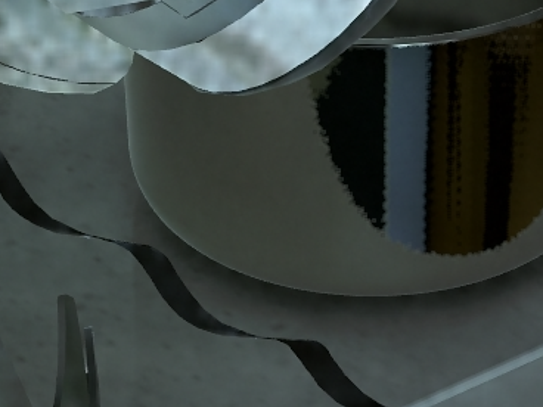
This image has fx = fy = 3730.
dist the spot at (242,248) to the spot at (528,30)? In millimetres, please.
roughly 117 mm
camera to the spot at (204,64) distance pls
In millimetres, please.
Looks like 936 mm.
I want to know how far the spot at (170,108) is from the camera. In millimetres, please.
It's roughly 1156 mm from the lens.
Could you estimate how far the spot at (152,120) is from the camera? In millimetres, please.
Its depth is about 1169 mm.
